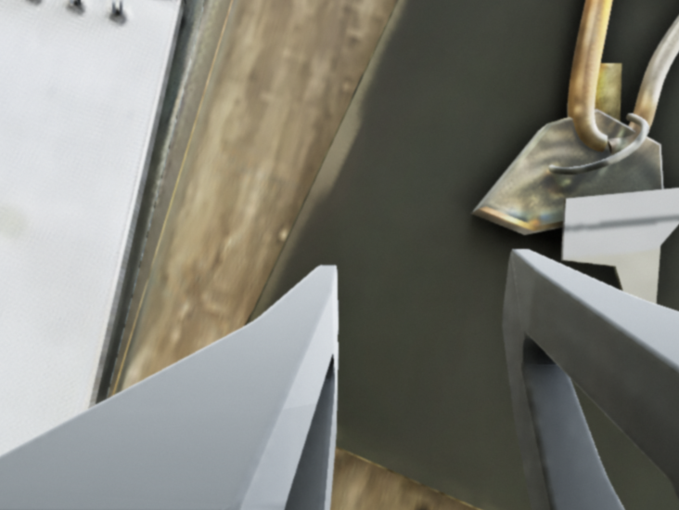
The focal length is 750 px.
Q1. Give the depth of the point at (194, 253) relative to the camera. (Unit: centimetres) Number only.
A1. 22.0

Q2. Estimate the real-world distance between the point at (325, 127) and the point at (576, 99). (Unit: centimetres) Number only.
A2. 7.5

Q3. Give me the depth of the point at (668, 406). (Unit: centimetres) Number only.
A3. 5.9

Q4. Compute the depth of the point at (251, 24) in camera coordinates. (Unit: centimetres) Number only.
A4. 23.1

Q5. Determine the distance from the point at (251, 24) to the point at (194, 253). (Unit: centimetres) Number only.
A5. 7.2

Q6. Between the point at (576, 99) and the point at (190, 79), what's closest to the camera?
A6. point at (576, 99)

